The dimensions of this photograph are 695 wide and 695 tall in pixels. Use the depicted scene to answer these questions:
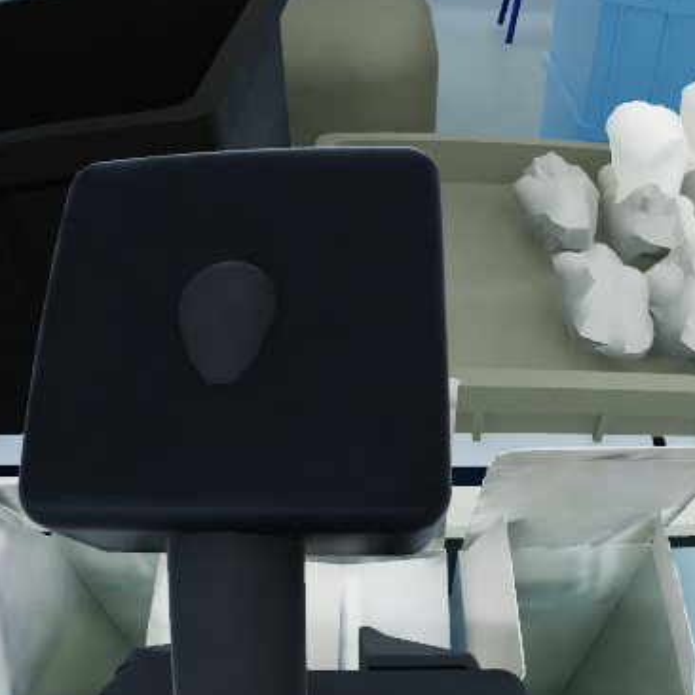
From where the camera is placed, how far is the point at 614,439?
0.465 metres

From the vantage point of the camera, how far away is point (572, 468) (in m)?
0.174

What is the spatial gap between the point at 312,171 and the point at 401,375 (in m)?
0.024

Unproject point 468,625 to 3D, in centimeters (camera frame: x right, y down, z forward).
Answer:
(3.7, 8.4, 20.6)

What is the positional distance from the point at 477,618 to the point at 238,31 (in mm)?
354

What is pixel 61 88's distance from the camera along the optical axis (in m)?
0.619

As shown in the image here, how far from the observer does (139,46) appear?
0.594 metres

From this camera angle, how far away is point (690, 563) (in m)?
0.218

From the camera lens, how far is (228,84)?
1.118ft

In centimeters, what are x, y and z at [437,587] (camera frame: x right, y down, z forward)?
(2.9, 7.6, 21.8)

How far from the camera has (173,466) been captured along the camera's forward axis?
6.2cm

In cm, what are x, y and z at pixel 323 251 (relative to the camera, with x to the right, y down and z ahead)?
(-0.2, -0.9, 7.0)

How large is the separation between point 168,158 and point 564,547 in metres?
0.196

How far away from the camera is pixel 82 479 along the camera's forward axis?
62 mm

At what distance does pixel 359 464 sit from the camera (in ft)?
0.201

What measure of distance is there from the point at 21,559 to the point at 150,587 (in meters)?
0.061
